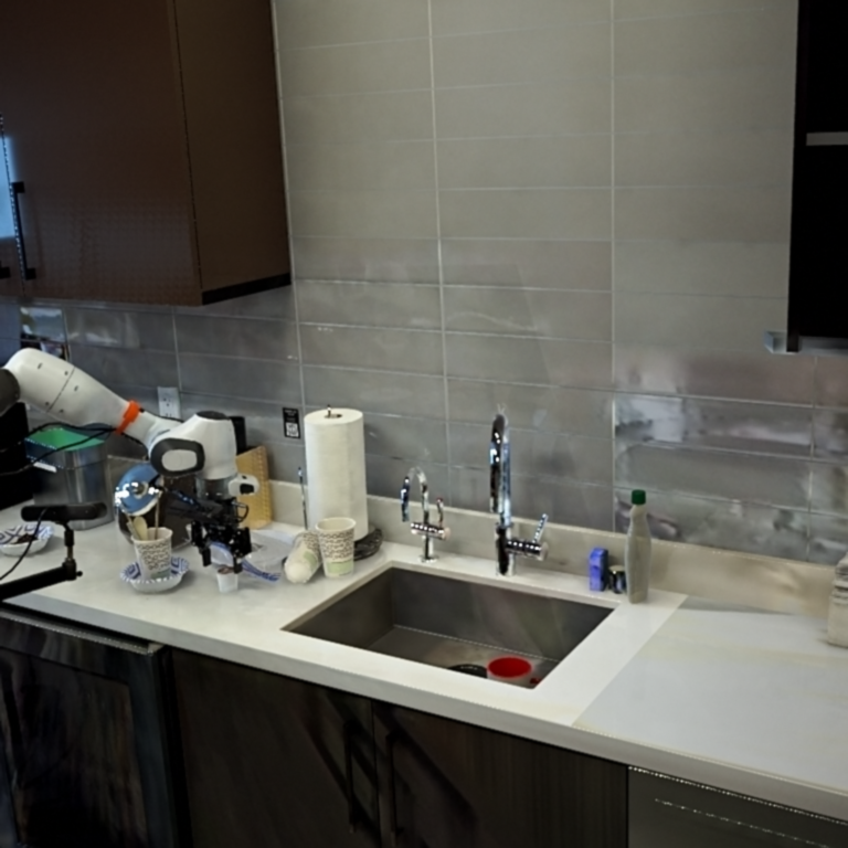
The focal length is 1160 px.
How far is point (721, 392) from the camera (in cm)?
227.6
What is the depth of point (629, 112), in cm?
223.4
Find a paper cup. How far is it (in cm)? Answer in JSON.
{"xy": [301, 558], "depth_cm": 253.2}
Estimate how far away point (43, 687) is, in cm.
257.9
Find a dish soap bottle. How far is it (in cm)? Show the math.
Location: (638, 561)
Endpoints: (638, 489), (638, 602)
Size in the image = 602 - 489 = 113 px
True size ≈ 23.5 cm
Depth = focal length × true size / size in the image = 1160 × 23.5 / 113 = 241.2 cm
